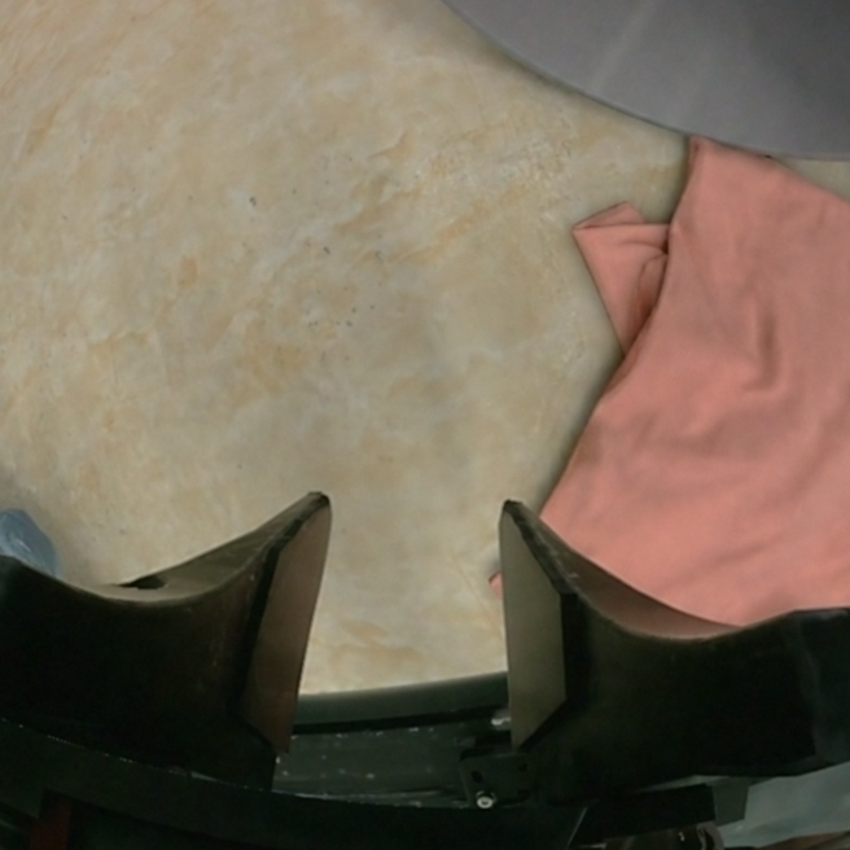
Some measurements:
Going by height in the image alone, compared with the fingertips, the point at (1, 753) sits lower.
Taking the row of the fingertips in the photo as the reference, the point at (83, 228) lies above it.
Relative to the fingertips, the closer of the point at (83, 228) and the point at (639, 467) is the point at (639, 467).
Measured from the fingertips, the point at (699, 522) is 17.3 cm away.
